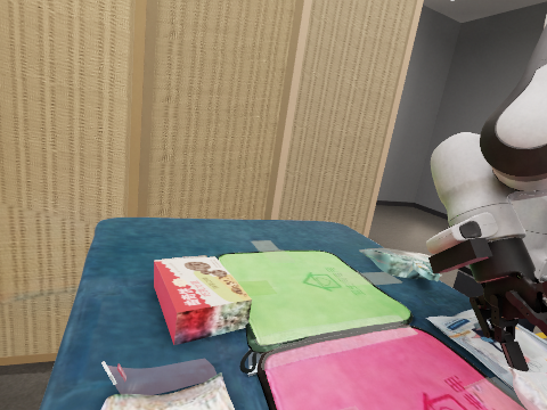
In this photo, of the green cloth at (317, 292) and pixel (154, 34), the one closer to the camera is the green cloth at (317, 292).
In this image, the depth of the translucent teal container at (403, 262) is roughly 653 mm.
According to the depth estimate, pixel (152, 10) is 938 mm from the camera.
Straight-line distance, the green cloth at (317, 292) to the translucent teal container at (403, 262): 232 mm.
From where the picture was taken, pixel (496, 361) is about 417 mm away.
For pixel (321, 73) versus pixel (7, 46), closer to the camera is pixel (7, 46).
